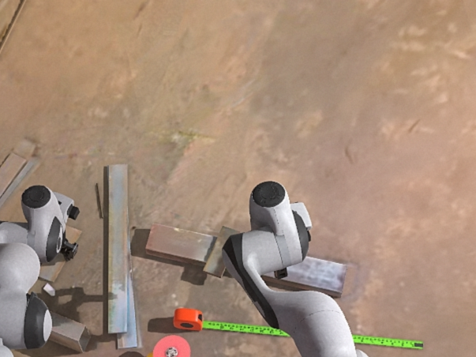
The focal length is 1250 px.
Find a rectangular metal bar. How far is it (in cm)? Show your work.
Position in the image: (163, 238)
Endpoints: (148, 238), (210, 251)
Apparent span = √((210 − 148)² + (251 − 238)²) = 63 px
Actual span ≈ 16.7 cm
Distance from the camera = focal length × actual span ÷ apparent span = 1250 × 16.7 ÷ 63 = 331.3 cm
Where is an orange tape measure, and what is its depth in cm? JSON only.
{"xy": [192, 321], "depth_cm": 313.0}
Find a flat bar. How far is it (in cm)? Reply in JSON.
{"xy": [118, 291], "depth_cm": 322.8}
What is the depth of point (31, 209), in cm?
296.1
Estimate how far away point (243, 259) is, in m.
2.59
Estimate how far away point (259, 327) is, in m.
3.18
